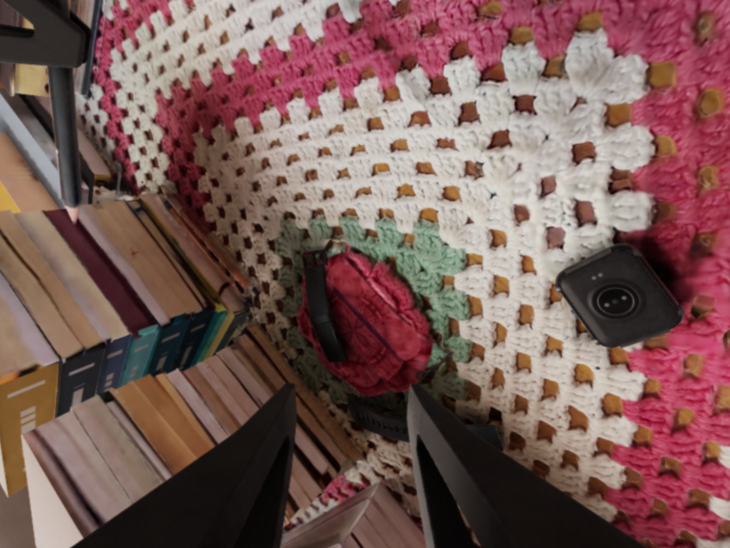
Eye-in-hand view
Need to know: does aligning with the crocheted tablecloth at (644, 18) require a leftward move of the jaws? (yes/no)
no
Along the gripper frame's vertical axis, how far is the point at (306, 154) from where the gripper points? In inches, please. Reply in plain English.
The gripper's vertical error to the point at (306, 154), expressed in its own frame, is 2.4 inches up.
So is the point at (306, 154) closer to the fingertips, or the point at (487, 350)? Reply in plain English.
That would be the point at (487, 350).
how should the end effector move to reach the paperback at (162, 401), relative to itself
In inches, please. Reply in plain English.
The move is 4.9 inches to the left, 3.5 inches down and 3.8 inches forward.
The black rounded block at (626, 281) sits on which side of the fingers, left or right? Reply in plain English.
I'm going with right.
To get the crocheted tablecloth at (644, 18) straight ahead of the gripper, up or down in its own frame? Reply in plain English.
In the gripper's frame, pointing straight at the crocheted tablecloth at (644, 18) requires the gripper to move up.
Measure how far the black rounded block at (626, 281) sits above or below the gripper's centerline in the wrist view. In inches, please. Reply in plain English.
A correction of 0.7 inches up.
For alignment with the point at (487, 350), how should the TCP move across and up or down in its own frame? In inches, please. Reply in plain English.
To line the gripper up with the point at (487, 350) in its own frame, it should move 3.3 inches to the right and 1.7 inches down.
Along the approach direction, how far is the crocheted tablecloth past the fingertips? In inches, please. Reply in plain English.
I'd say 3.3 inches.
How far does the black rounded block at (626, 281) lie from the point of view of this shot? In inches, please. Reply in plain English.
Maybe 6.2 inches.
